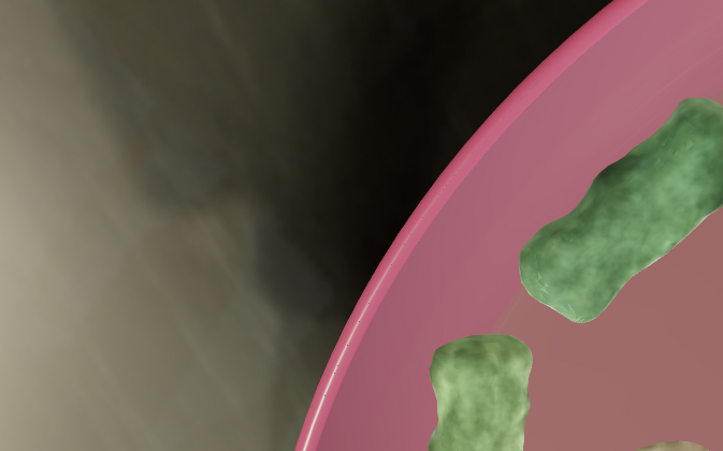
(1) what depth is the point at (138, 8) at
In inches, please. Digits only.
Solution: 6.5
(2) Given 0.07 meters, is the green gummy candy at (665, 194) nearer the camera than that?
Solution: No.
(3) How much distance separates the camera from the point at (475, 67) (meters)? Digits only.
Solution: 0.168
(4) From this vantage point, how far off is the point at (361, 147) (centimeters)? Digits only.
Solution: 16.9
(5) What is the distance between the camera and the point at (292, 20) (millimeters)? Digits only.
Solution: 166
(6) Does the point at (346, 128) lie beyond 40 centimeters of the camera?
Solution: No.
